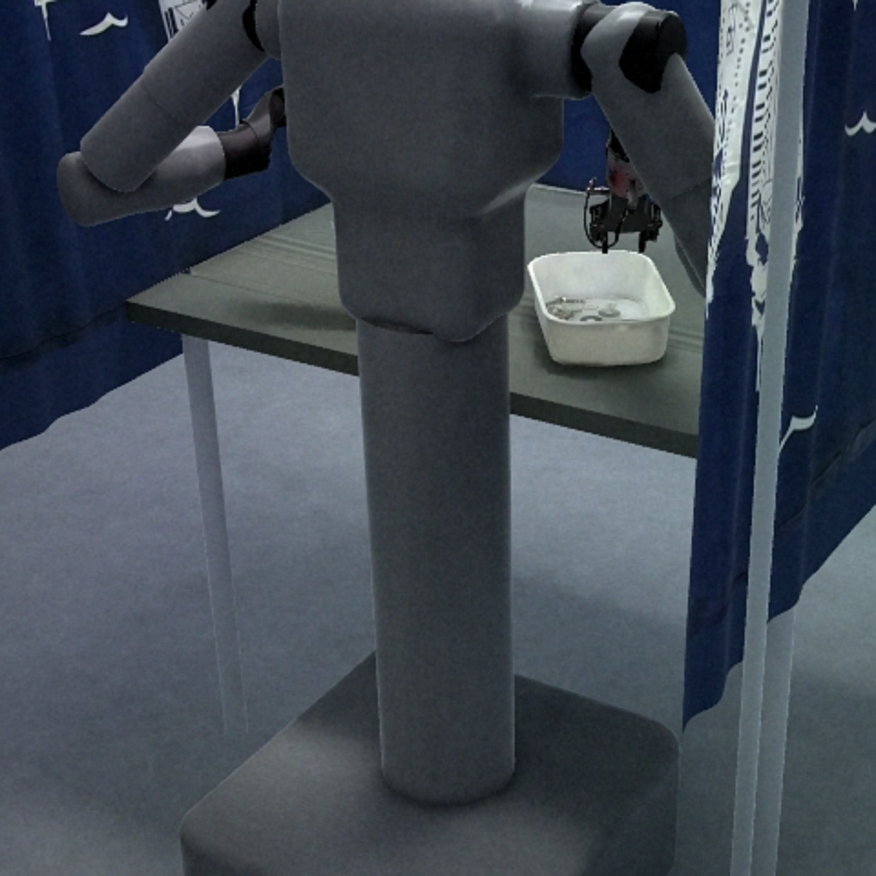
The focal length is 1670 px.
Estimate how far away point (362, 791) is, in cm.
209.9
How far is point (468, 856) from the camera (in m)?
1.983
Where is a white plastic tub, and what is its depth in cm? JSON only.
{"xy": [645, 303], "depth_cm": 218.5}
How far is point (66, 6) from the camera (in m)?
2.082
